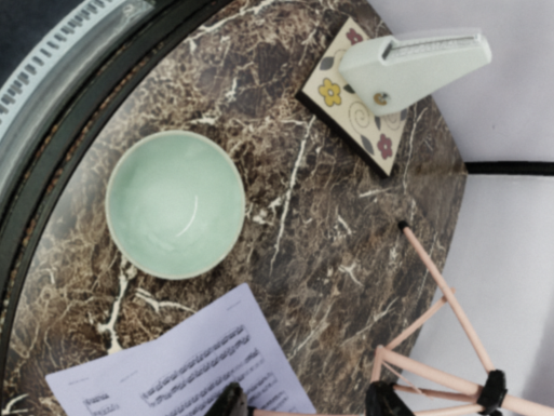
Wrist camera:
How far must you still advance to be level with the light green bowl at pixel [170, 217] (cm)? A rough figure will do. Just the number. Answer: 16
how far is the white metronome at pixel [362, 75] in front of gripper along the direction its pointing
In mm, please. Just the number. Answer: 324
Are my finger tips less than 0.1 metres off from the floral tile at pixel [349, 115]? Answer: No
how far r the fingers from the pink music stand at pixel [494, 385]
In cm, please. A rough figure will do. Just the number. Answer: 31
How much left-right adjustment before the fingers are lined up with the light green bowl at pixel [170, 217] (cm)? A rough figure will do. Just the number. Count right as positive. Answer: -13
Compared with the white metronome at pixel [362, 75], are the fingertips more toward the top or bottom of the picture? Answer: Bottom
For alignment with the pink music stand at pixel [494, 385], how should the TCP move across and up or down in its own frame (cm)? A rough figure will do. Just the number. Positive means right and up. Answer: 23, -17
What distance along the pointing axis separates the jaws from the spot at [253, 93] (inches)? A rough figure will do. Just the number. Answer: 10
